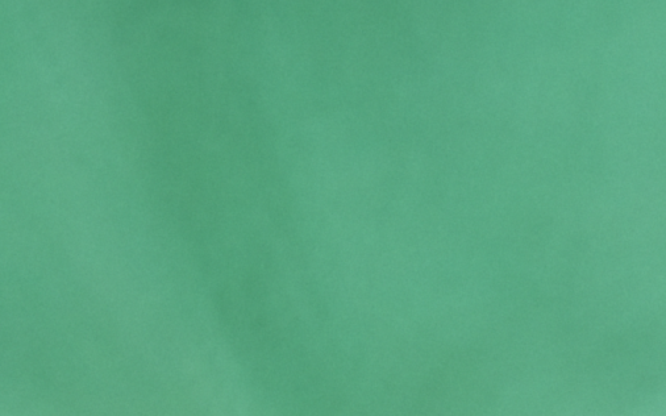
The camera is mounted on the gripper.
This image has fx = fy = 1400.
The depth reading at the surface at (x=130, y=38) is 4.8 inches.
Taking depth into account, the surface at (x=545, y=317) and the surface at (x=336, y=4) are 2.0 inches apart.
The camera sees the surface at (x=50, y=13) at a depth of 4.7 inches.
